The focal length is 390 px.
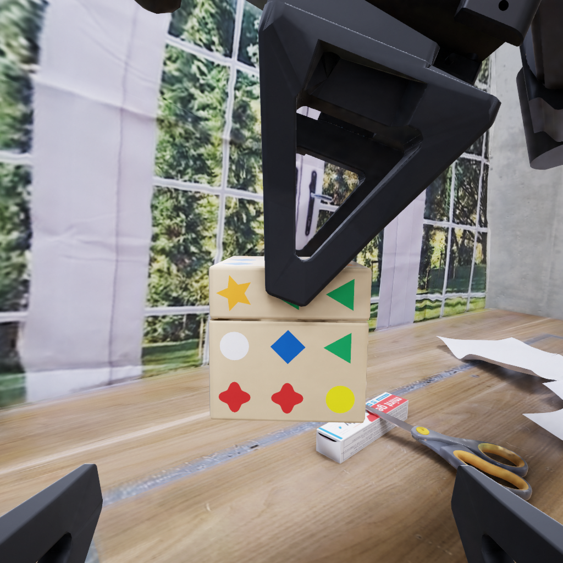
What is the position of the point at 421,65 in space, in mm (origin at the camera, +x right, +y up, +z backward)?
(35, 55, -99)

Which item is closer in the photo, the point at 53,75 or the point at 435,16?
the point at 435,16

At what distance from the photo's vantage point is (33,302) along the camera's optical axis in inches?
20.79

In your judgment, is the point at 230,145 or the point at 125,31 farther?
the point at 230,145

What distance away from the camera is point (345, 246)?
0.121 m

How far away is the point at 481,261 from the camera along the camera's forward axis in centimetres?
122.1

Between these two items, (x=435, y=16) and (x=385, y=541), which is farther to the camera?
(x=385, y=541)

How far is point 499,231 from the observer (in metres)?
1.254

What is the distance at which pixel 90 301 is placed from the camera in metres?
0.566

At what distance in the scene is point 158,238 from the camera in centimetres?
60.1

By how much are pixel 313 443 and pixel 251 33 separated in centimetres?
61.9

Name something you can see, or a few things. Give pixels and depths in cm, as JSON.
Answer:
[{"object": "white paper sheet", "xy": [555, 425], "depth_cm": 48.0}, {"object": "scissors", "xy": [450, 445], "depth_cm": 41.6}]

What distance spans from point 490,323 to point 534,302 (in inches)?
9.00

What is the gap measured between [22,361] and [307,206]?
1.756 feet

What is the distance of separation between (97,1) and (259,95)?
260 millimetres

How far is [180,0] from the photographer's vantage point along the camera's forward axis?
0.476 feet

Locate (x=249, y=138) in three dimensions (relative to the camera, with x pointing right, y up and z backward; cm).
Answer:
(-5.5, 24.3, -66.4)

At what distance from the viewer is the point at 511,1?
0.317 ft
